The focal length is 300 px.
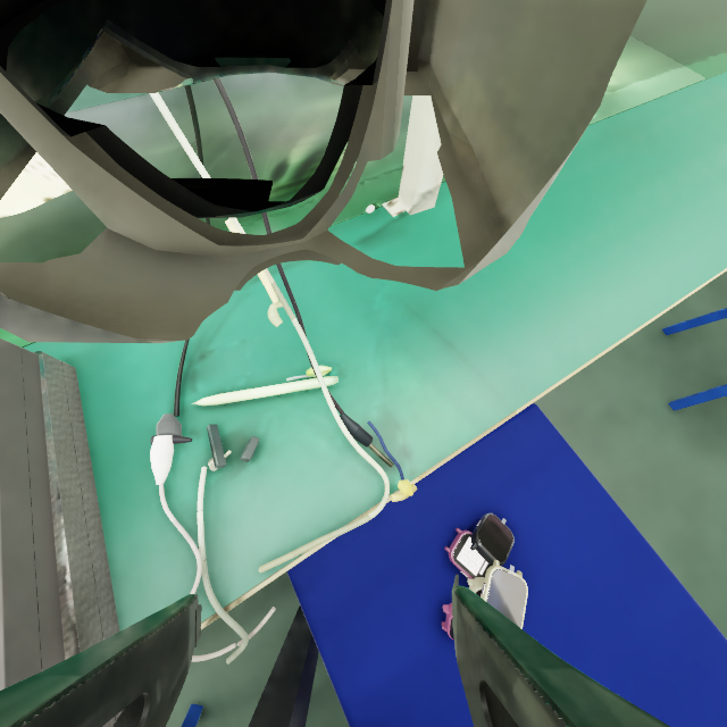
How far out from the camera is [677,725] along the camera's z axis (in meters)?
0.301

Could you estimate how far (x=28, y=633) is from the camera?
0.609 feet

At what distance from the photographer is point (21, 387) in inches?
9.84

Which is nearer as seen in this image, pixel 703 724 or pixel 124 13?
pixel 124 13

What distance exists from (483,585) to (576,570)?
0.139 meters

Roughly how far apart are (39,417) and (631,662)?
63.5cm

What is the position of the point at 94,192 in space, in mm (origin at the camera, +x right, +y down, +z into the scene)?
(-12, -8, 14)

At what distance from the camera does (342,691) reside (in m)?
0.299

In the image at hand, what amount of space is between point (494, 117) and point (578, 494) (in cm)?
49.1

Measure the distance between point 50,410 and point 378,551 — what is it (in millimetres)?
357

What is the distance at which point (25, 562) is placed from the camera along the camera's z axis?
0.655 feet

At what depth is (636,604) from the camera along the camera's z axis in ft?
1.114

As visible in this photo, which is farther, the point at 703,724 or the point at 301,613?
the point at 301,613

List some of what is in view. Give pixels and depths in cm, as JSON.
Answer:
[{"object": "pale green stick", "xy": [300, 386], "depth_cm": 31.1}, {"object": "dark grey foam tray", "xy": [88, 556], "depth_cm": 23.7}, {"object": "watch", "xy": [487, 533], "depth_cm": 33.8}, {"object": "white cable", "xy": [297, 324], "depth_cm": 26.2}]

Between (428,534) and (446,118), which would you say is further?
(428,534)

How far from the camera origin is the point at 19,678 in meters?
0.173

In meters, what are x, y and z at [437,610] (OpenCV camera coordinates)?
(0.083, 0.275, 0.329)

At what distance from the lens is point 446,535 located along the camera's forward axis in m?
0.358
